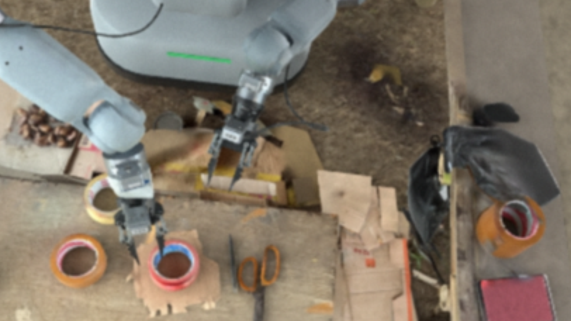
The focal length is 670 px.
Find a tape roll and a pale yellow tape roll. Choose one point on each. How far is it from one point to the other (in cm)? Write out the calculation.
Tape roll: at (508, 248), depth ≈ 123.6 cm
Pale yellow tape roll: at (94, 213), depth ≈ 140.4 cm
Gap in the image plane ≈ 82.8 cm
Depth gap = 140.4 - 123.6 = 16.8 cm
Total distance = √(gap in the image plane² + depth gap²) = √(82.8² + 16.8²) = 84.5 cm
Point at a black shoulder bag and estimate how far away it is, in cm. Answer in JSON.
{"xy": [429, 211], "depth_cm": 149.1}
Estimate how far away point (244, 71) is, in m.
1.368
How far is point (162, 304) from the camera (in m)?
1.396
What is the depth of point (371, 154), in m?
1.943
